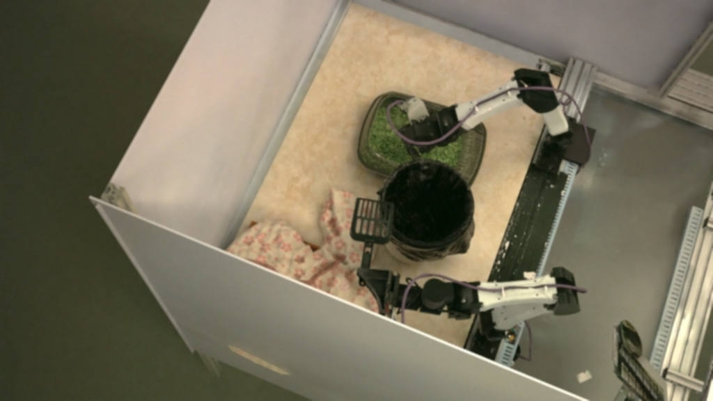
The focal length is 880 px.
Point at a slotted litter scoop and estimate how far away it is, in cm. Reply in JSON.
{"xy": [379, 240], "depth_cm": 210.5}
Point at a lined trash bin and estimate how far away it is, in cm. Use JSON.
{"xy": [419, 237], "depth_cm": 248.1}
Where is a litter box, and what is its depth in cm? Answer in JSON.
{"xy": [380, 166], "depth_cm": 251.2}
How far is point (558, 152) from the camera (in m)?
2.610
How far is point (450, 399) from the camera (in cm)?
181.8
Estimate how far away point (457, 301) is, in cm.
204.0
